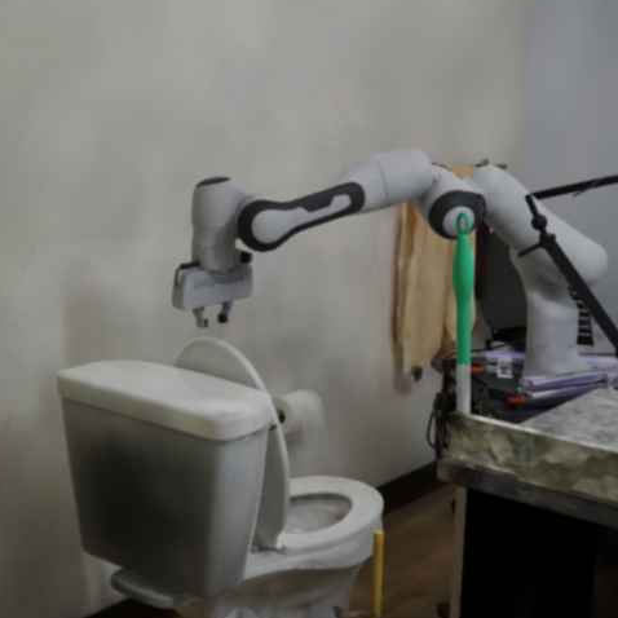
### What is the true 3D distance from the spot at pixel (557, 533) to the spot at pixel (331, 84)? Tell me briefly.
Roughly 1.66 meters.

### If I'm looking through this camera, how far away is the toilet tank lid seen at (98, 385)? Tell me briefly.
Close to 2.37 meters.

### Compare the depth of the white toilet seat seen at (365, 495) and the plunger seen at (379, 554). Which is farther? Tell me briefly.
The white toilet seat is the more distant one.

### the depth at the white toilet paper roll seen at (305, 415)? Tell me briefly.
Maybe 3.31 meters.

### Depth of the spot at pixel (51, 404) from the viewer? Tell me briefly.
Close to 2.74 meters.

